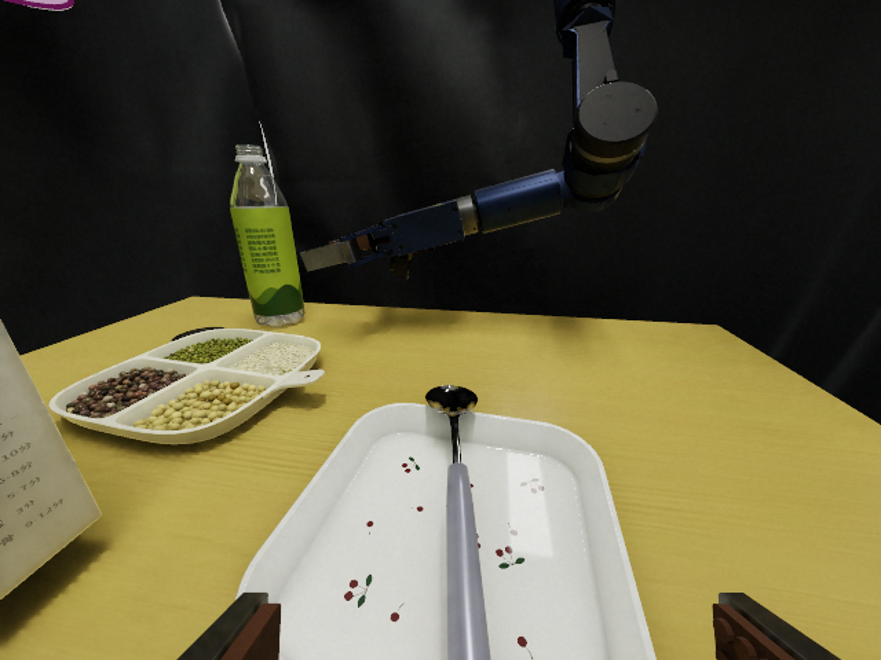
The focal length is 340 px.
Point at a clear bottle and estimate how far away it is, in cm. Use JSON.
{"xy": [259, 255], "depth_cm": 39.4}
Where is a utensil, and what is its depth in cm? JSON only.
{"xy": [465, 591], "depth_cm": 11.3}
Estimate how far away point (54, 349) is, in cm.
37.4
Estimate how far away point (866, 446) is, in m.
0.235
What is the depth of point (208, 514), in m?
0.184
